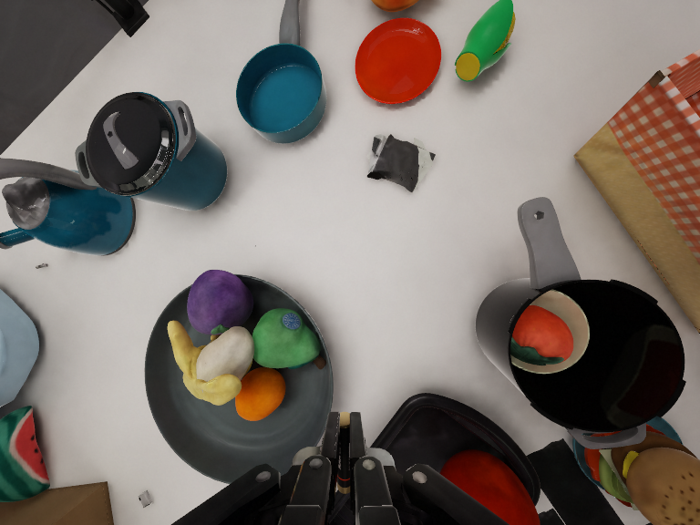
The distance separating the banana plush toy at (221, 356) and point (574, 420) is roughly 0.31m.
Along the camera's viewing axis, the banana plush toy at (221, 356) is 0.21m out.
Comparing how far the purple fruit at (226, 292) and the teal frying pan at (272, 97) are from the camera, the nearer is the purple fruit.
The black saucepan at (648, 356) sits 0.17m from the camera.
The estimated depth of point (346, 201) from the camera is 0.28m.
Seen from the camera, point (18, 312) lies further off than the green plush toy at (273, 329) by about 0.11m.
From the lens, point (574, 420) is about 0.17m away.
